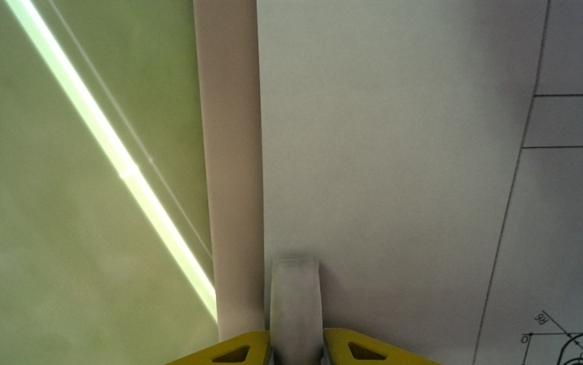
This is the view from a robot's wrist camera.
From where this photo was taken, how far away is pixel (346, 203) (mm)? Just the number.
83
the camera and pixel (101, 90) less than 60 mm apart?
no
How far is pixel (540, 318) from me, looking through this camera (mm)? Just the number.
97
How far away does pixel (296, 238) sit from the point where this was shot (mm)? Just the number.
85
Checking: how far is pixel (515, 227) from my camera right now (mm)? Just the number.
86
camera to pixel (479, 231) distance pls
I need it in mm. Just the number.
87
